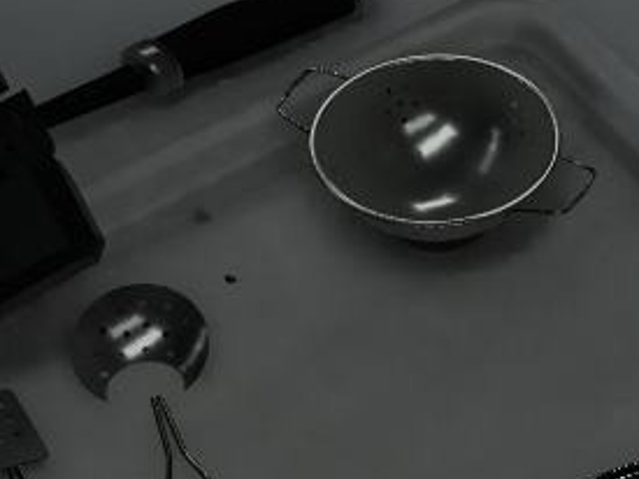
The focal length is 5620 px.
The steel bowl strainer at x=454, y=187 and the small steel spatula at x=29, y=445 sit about 0.21m from each other.
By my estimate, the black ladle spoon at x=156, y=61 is 2.24m from the camera.
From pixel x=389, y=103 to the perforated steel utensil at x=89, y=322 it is 0.15m.
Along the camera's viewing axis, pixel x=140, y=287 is 2.15m out.
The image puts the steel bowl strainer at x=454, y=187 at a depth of 2.20m.
